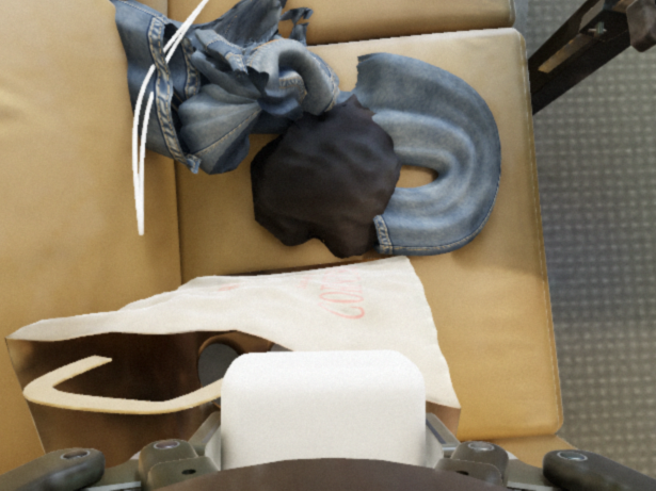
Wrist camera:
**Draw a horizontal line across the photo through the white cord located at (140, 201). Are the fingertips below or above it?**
Below.

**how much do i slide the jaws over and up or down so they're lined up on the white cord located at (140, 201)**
Left: 6.3 in; up: 5.0 in.

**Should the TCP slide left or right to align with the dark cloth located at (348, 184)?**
Right.

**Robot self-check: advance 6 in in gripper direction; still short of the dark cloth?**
Yes.

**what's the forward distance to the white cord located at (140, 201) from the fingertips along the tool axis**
About 9.5 in.

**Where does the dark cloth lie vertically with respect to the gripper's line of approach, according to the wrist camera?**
Up: 7.0 in.

